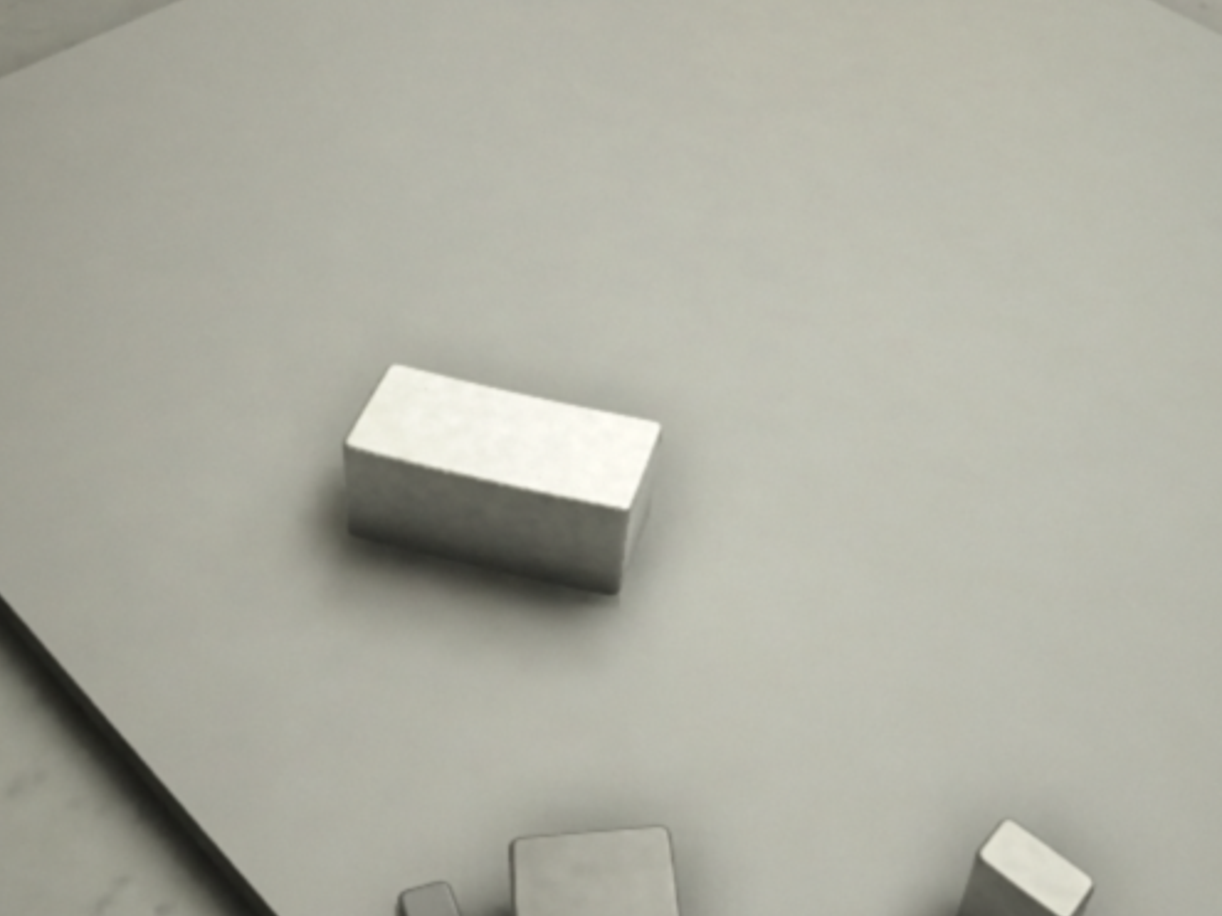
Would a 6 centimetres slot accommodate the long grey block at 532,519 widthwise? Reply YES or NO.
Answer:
YES.
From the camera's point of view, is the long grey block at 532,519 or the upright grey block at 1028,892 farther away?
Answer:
long grey block
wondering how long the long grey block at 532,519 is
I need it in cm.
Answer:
4.7
